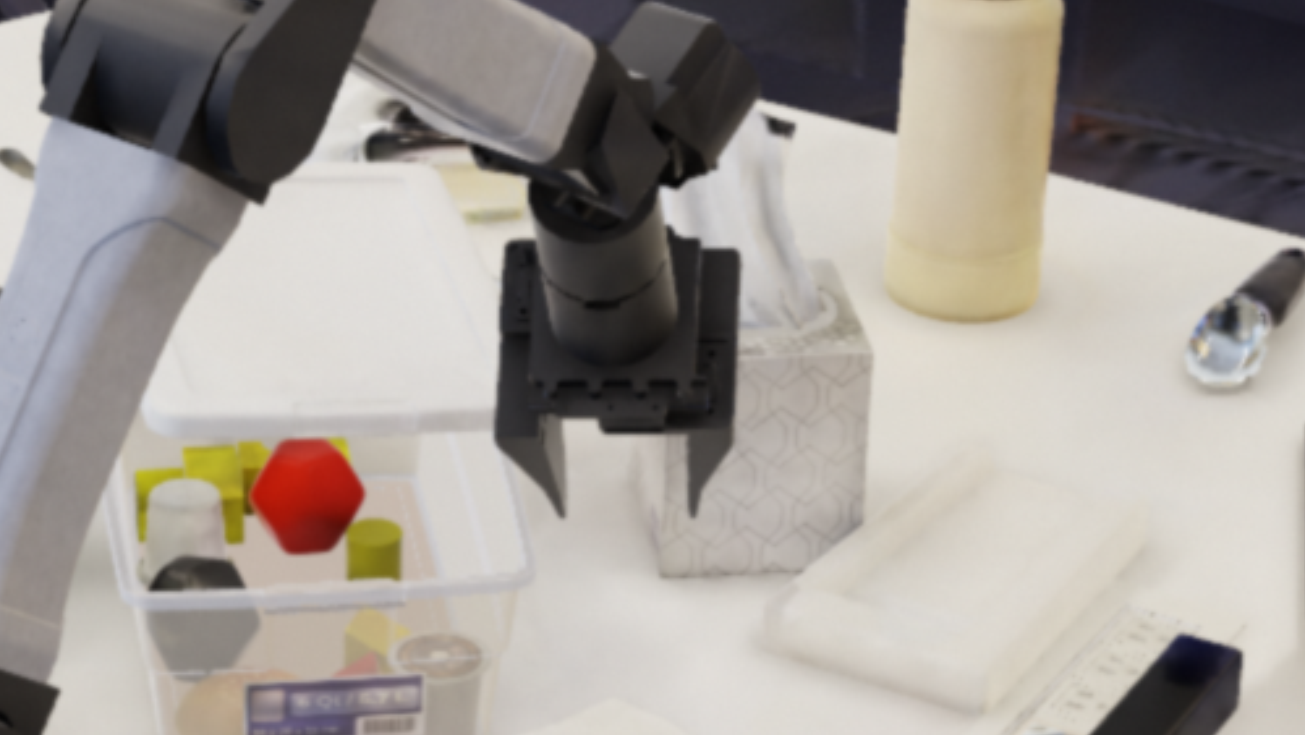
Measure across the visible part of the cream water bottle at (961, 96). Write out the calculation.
Physical span ≈ 9.2 cm
Endpoints: (899, 101), (1056, 90)
Span in the image = √((1056 − 899)² + (101 − 90)²) = 157 px
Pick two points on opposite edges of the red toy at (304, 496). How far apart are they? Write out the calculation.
Physical span ≈ 5.6 cm
Endpoints: (268, 533), (345, 456)
Span in the image = √((345 − 268)² + (533 − 456)²) = 109 px
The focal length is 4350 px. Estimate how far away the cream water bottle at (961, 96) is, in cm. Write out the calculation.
Depth = focal length × physical span / span in the image = 4350 × 9.2 / 157 = 254.9 cm
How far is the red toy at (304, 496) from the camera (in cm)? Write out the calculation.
Depth = focal length × physical span / span in the image = 4350 × 5.6 / 109 = 223.5 cm
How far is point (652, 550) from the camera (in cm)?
231.0
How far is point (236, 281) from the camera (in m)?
2.304
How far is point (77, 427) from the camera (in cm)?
157.9
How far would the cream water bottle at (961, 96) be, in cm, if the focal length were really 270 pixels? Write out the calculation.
Depth = focal length × physical span / span in the image = 270 × 9.2 / 157 = 15.8 cm
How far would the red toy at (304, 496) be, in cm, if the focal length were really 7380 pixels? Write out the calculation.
Depth = focal length × physical span / span in the image = 7380 × 5.6 / 109 = 379.2 cm
